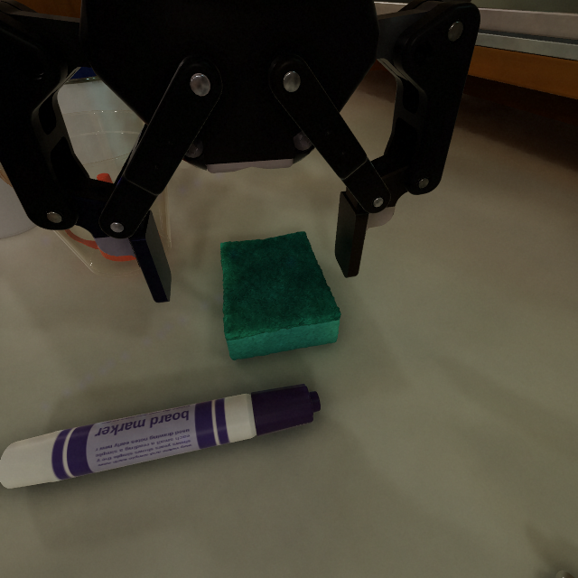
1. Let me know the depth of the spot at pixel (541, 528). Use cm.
11.6
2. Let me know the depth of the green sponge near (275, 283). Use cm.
17.6
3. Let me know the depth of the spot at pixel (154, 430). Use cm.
12.3
